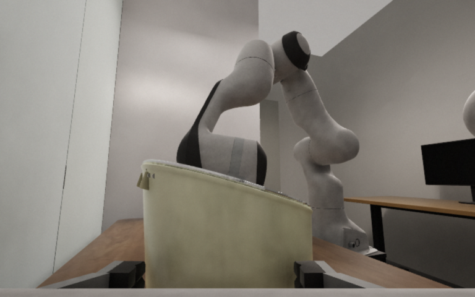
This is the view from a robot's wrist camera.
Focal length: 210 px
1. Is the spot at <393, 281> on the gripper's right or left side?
Right
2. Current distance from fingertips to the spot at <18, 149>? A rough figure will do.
0.45 m
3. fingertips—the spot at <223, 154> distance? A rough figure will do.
0.30 m
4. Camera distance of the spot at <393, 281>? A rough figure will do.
0.34 m
